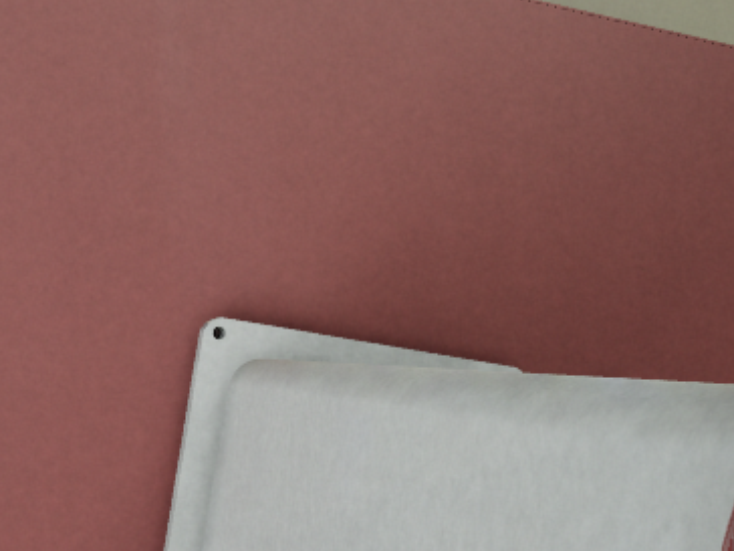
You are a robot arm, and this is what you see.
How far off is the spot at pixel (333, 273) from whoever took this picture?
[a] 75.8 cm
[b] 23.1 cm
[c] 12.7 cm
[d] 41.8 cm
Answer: a
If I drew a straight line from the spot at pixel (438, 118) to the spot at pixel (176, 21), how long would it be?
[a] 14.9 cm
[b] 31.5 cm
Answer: a
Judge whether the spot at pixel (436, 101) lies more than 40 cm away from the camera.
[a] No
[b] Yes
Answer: b
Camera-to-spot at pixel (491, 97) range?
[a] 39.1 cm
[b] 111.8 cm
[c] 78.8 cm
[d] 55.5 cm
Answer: c
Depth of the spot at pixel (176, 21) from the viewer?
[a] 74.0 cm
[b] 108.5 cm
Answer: a
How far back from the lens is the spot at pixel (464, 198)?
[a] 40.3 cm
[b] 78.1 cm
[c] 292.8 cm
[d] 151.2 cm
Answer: b
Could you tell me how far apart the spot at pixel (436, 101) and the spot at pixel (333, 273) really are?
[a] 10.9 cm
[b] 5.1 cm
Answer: a
